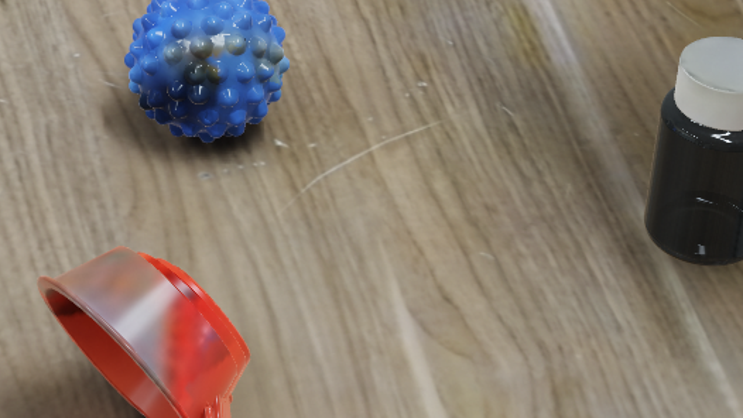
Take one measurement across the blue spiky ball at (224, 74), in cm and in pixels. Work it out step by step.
True size ≈ 6.0 cm
Edges: (147, 11), (268, 110)
Size in the image = √((268 − 147)² + (110 − 11)²) = 156 px
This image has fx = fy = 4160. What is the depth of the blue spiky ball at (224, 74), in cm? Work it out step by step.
Depth = focal length × true size ÷ size in the image = 4160 × 6.0 ÷ 156 = 160.0 cm
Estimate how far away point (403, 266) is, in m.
1.549
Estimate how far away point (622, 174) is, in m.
1.609
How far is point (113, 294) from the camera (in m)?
1.404
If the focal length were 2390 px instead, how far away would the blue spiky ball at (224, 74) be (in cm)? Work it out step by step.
Depth = focal length × true size ÷ size in the image = 2390 × 6.0 ÷ 156 = 91.9 cm
